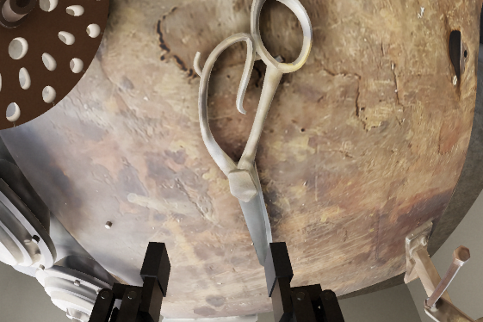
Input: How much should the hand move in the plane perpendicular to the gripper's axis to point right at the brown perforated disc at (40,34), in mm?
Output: 98mm left; 102mm up
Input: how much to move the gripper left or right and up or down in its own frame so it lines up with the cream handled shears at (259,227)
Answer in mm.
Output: 39mm right; 80mm down
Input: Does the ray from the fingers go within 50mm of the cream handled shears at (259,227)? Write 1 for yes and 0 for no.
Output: 0
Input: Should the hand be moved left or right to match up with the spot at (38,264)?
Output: Left
